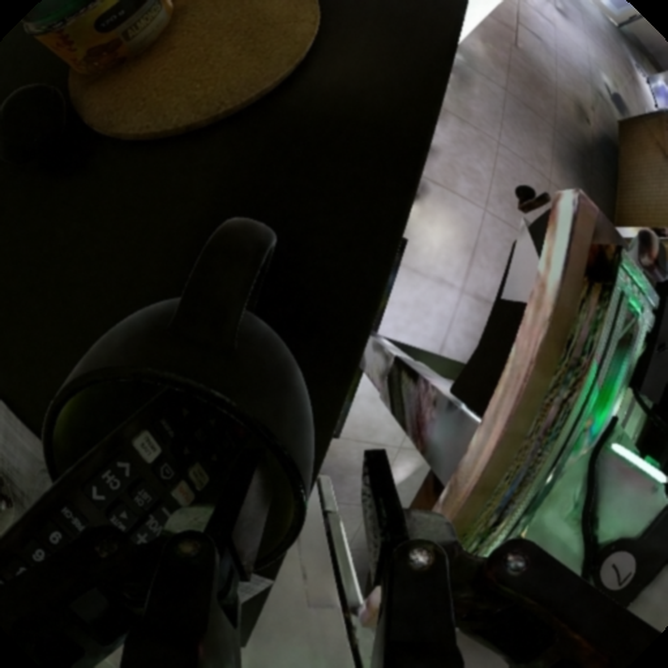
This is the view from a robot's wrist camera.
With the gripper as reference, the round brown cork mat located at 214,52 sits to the left.
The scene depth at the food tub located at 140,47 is 0.104 meters.
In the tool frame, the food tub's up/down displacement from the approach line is 0.218 meters up.
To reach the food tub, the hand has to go left.
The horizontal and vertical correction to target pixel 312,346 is 0.006 meters to the left and 0.015 meters up.
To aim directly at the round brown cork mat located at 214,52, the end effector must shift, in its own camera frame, up.
